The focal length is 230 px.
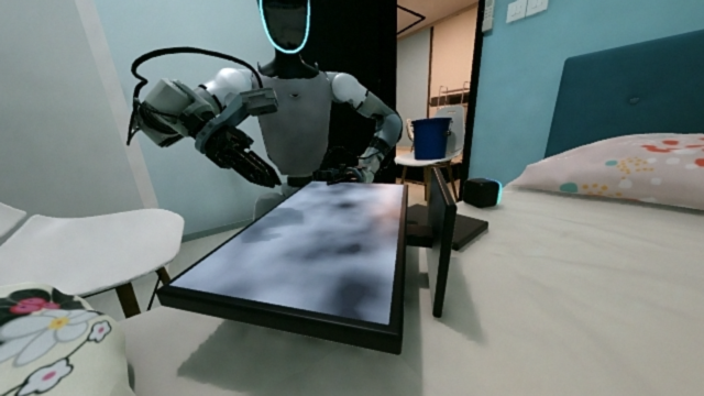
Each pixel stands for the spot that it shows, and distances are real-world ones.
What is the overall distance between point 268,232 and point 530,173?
88.5cm

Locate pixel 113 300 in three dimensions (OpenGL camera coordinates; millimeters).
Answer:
(-1072, -463, -1026)

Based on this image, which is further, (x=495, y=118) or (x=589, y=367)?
(x=495, y=118)

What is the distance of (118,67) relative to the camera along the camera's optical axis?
1.22 meters

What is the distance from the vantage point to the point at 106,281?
462 millimetres

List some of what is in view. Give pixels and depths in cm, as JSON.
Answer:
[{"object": "monitor", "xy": [327, 244], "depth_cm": 30.2}, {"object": "blue container", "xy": [432, 129], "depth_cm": 162.2}, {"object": "pink patterned pillow", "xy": [614, 169], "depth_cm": 63.8}, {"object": "small speaker", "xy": [486, 198], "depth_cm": 64.1}]

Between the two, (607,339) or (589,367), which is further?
(607,339)

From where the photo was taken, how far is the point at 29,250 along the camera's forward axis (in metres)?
0.60

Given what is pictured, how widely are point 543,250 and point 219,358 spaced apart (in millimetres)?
558

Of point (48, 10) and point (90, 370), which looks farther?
point (48, 10)

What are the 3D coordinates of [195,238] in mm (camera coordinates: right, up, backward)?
(-1090, -279, -1586)

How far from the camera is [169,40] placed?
130.9 centimetres

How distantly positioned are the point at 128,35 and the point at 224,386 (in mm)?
1790

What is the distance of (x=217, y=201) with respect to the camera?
5.335 ft

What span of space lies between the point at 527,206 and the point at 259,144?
1649mm

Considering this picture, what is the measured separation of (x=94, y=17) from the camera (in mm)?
1046

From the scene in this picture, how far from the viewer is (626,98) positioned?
882 millimetres

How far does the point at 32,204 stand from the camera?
0.88 m
